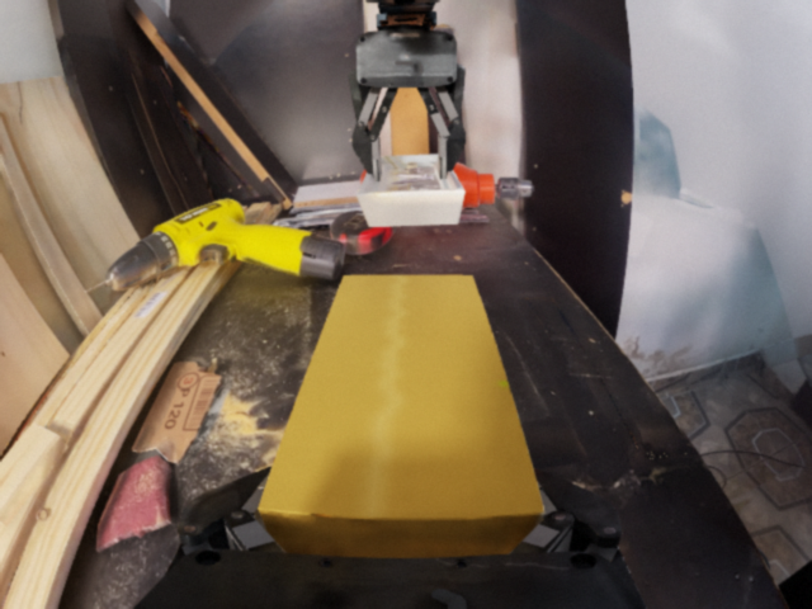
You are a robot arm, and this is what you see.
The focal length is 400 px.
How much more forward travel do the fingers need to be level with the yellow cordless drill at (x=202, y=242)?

around 0.199 metres

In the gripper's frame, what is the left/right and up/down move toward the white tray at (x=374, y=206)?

left 0.020 metres and up 0.147 metres

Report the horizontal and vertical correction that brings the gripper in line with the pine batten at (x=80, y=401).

left 0.209 metres and up 0.012 metres

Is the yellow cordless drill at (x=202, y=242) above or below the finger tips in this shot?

above

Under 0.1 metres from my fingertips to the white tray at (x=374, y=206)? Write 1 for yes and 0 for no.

0

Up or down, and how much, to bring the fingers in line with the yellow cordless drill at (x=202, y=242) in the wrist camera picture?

up 0.137 metres

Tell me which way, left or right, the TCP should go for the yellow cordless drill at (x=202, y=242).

left

